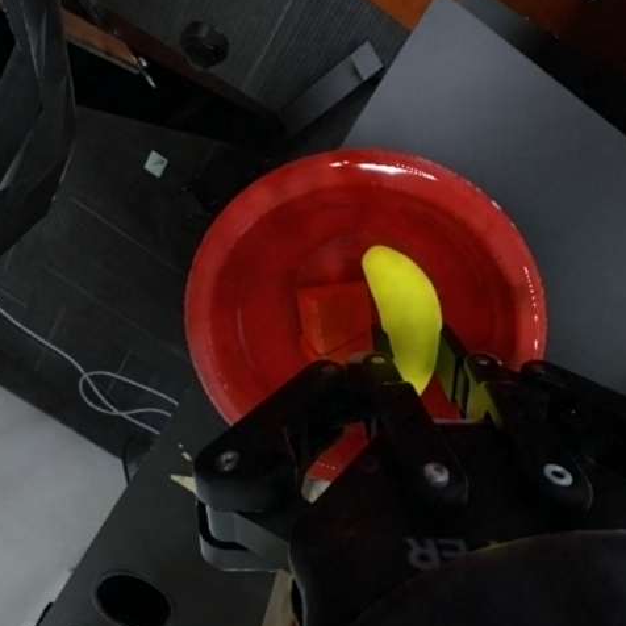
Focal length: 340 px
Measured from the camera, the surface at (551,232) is 17.3 cm away.
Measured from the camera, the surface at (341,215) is 17.3 cm away.
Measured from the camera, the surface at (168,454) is 29.2 cm away.
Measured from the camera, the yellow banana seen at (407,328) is 14.7 cm away.
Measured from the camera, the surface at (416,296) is 14.2 cm away.
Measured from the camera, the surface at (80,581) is 37.1 cm away.
